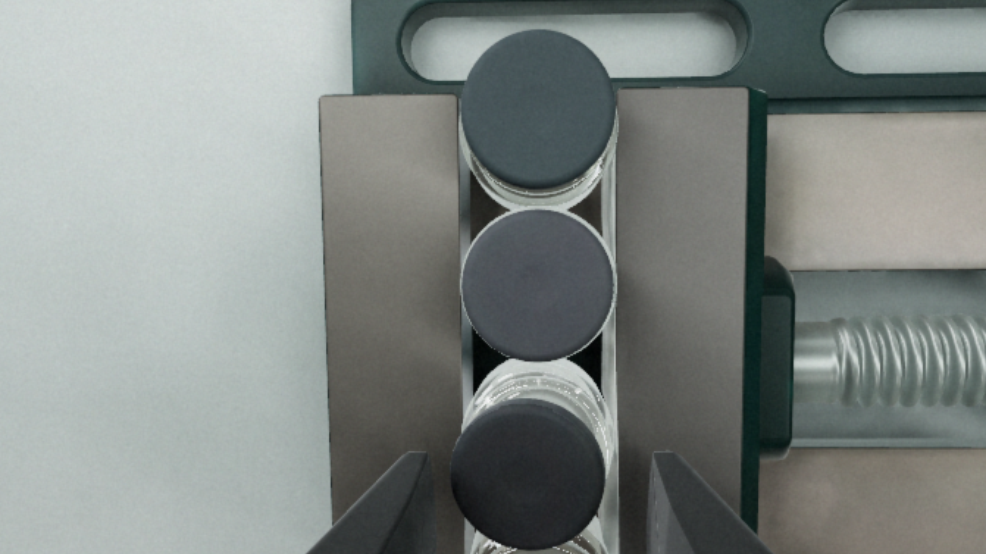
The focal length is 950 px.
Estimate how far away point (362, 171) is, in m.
0.131
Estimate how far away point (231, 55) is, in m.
0.173
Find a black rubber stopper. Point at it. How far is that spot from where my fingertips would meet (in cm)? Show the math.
Where the fingertips would meet: at (541, 490), depth ≈ 11.9 cm
Black rubber stopper: at (554, 463), depth ≈ 11.2 cm
Forward = object depth − fingertip depth = 11.2 − 11.9 = -0.7 cm
Right of the fingertips ≈ 0.1 cm
Down from the fingertips ≈ -0.4 cm
Straight-line distance = √(forward² + right² + down²) = √((-0.7)² + 0.1² + (-0.4)²) = 0.8 cm
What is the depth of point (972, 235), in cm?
14.7
